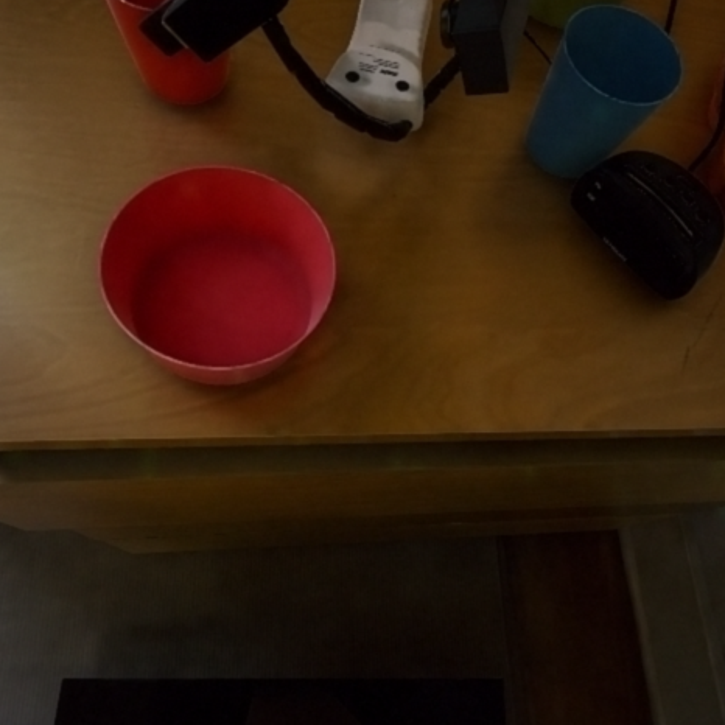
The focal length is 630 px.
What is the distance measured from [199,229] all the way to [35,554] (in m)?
0.837

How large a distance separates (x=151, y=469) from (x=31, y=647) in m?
0.775

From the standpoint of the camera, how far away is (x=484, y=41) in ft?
0.902

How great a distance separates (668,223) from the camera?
38.8 centimetres

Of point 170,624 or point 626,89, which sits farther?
point 170,624

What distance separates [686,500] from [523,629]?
1.811 feet

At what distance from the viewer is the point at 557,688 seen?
1.039 metres

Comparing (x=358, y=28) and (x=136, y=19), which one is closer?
(x=136, y=19)

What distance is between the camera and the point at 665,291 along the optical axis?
406 millimetres

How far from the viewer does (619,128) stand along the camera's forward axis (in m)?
0.381

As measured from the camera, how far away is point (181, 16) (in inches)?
11.27

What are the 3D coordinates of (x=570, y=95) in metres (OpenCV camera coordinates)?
(0.124, -0.159, 0.375)

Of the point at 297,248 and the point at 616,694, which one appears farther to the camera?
the point at 616,694

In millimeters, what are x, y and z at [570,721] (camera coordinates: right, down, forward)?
(337, 581, 1023)

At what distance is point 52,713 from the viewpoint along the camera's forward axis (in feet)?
3.030

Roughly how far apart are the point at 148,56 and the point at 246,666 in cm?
89.4

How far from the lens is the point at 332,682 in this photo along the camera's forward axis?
0.870 m
